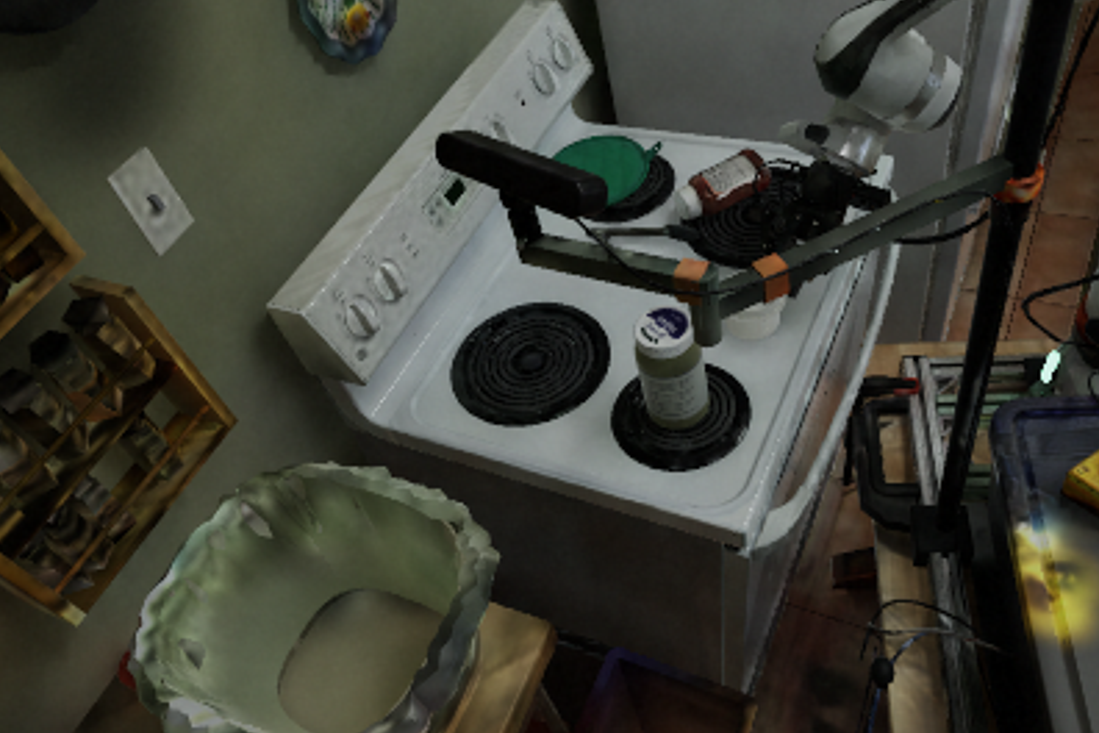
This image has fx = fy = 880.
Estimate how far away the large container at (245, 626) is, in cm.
95.2
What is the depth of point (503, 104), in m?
1.395
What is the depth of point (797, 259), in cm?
71.5
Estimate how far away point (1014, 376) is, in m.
1.311
